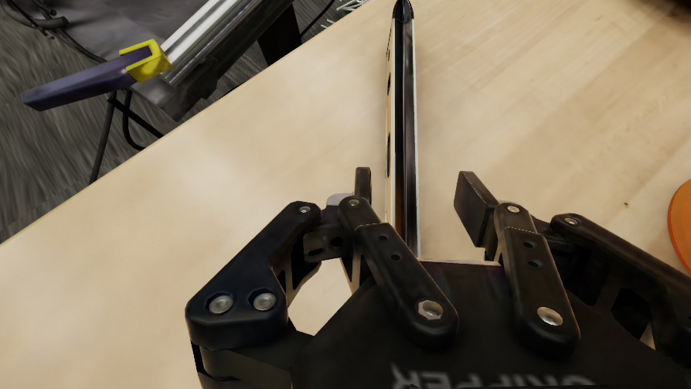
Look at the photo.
Which is closer to the end-of-arm tool, the surface at 608,201 or the surface at 651,31?
Answer:
the surface at 608,201
